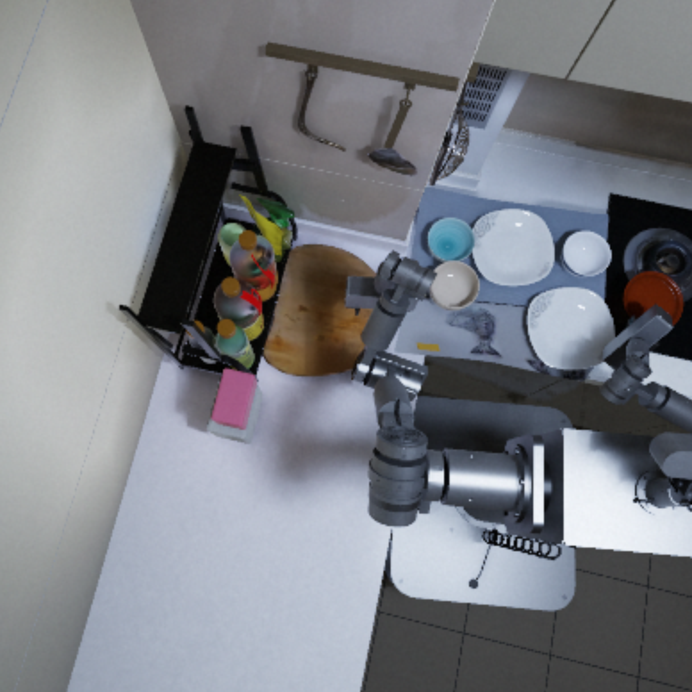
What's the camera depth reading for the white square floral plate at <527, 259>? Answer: about 1.70 m
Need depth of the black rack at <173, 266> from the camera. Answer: about 1.23 m
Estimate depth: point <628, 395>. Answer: about 1.37 m
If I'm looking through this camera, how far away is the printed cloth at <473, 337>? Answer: about 1.65 m
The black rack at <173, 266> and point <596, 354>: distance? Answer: about 1.05 m
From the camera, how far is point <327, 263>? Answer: about 1.66 m
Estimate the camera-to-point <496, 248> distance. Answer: about 1.71 m
